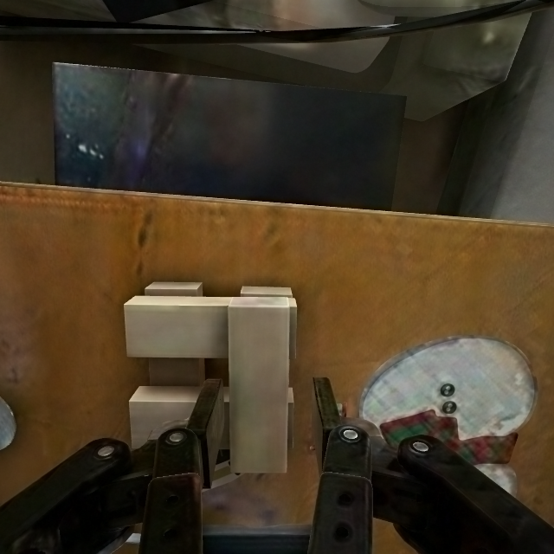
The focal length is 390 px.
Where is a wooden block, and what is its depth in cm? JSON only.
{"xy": [267, 370], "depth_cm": 16.0}
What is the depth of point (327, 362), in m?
0.21
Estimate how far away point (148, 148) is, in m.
0.70
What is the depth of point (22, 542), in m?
0.08
